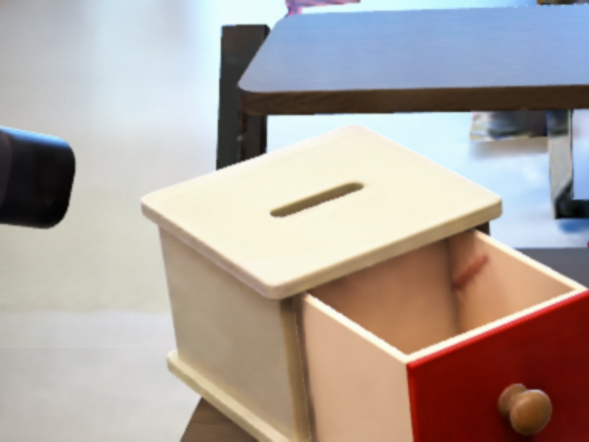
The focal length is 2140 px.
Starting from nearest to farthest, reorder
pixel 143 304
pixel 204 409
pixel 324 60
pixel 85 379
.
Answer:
pixel 204 409, pixel 324 60, pixel 85 379, pixel 143 304

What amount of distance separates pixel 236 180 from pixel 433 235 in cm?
13.5

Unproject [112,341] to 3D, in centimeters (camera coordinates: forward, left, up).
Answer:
(282.5, 24.1, -15.9)

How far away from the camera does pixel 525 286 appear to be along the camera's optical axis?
111.5 centimetres

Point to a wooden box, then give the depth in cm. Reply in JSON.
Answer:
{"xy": [298, 336], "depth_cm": 111.6}

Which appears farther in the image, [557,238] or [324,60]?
[557,238]

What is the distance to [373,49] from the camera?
1.333m

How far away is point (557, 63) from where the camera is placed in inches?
50.23

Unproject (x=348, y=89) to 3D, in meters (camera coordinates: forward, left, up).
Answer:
(1.271, -0.032, 0.078)

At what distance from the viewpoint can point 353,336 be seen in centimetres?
106.0

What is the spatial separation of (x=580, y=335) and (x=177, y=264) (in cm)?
24.6

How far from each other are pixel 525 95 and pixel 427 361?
0.905ft

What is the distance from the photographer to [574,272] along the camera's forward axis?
130.9 cm

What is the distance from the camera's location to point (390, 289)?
45.59 inches

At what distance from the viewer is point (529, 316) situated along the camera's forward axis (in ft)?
3.447

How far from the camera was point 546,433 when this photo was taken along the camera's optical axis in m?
1.081

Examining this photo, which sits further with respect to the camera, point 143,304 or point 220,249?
point 143,304
